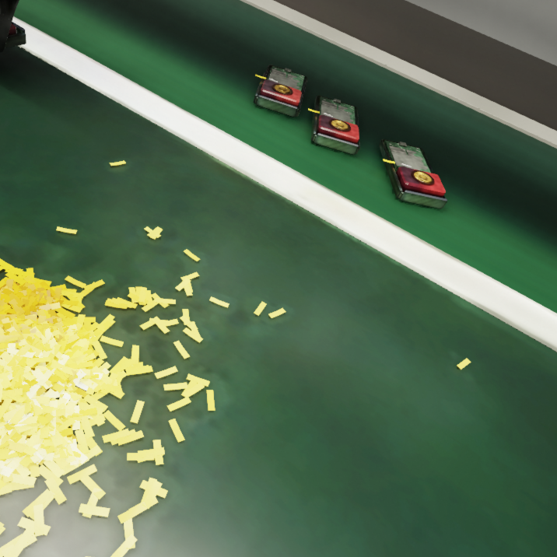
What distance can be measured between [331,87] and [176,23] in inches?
9.38

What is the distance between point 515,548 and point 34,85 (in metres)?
0.544

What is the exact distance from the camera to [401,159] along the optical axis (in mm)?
556

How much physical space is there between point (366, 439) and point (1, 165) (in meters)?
0.344

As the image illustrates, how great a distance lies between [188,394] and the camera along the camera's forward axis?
275 mm

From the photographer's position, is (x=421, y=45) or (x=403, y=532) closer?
(x=403, y=532)

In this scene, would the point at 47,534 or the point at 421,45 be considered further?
the point at 421,45

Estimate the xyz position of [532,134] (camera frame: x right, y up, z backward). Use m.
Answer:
(0.373, 0.211, -0.754)

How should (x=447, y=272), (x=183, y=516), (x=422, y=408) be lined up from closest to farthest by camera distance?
(x=183, y=516), (x=422, y=408), (x=447, y=272)

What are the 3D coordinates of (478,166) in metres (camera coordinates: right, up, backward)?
(0.248, 0.138, -0.629)

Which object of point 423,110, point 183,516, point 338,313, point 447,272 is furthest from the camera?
point 423,110

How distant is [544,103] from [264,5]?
0.507 metres

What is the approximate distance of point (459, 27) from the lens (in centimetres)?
109.3

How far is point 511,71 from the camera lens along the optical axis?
3.143 feet

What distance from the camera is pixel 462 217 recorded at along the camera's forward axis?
528 millimetres

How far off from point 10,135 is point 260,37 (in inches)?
18.08

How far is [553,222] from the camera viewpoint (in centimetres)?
57.8

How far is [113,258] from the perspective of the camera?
1.105ft

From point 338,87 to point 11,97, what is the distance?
0.422 m

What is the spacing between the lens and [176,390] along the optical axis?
277 millimetres

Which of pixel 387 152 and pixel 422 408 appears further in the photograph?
pixel 387 152

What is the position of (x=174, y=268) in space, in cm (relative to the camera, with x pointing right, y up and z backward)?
(-7.7, 0.7, -34.7)

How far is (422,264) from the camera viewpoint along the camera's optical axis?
1.437ft
